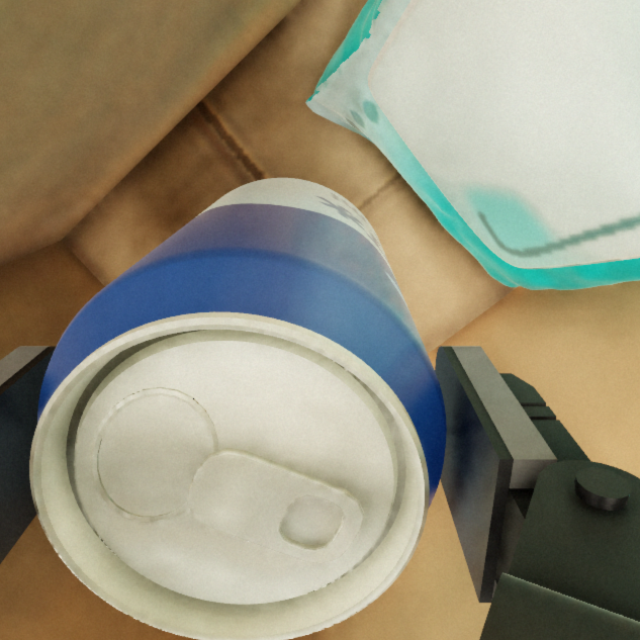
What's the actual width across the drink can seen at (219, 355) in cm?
6.2

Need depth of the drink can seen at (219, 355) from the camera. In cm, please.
7.0

